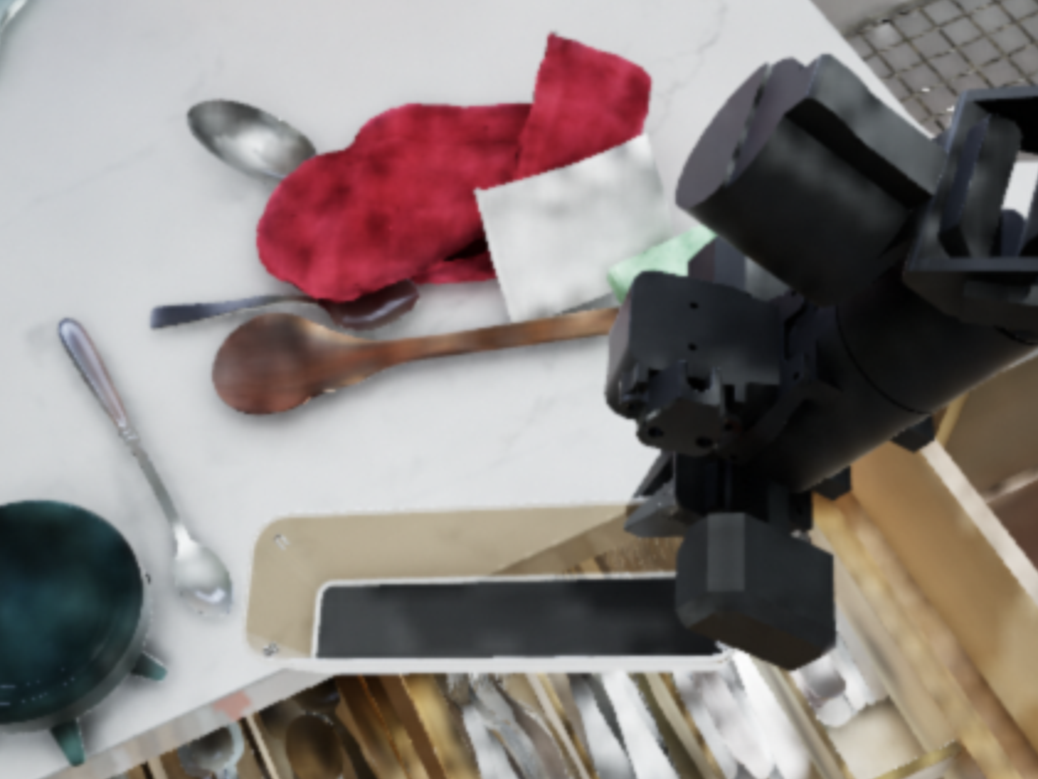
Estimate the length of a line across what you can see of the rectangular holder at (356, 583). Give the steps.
Physical size ~ 7.7 cm
Edge pixels: (489, 503), (489, 672)
Apparent size = 672 - 503 = 169 px
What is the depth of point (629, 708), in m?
0.836
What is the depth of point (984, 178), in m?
0.409
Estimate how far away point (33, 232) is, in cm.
83.7
